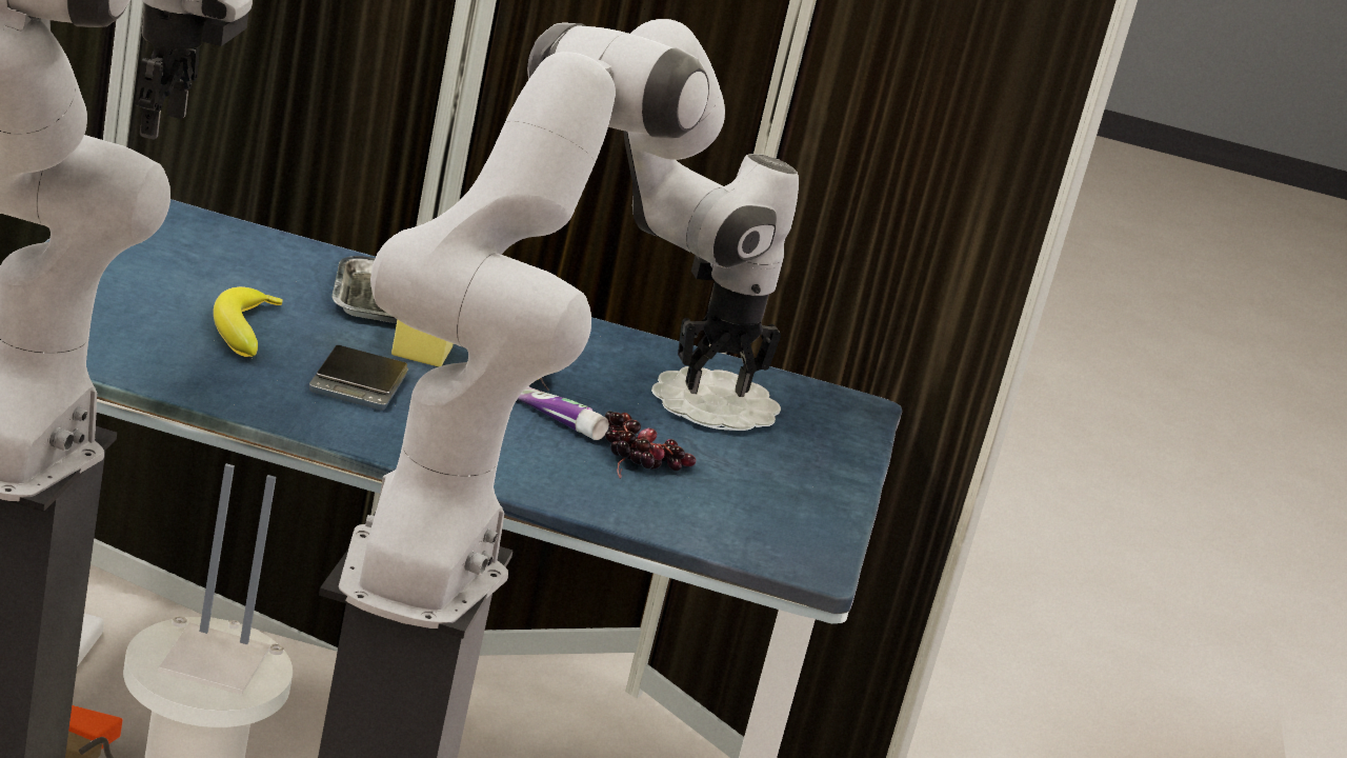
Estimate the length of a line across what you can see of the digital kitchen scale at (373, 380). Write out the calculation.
True size ≈ 10.2 cm
Edge pixels: (321, 367), (397, 387)
Size in pixels = √((397 - 321)² + (387 - 367)²) = 79 px
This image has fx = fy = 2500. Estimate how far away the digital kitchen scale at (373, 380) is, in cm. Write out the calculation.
Distance from the camera = focal length · true size / size in pixels = 2500 · 10.2 / 79 = 322.8 cm
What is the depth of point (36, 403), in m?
2.847
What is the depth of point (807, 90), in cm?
362.6
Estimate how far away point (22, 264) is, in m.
2.827
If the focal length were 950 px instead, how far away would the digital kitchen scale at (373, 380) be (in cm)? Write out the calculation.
Distance from the camera = focal length · true size / size in pixels = 950 · 10.2 / 79 = 122.7 cm
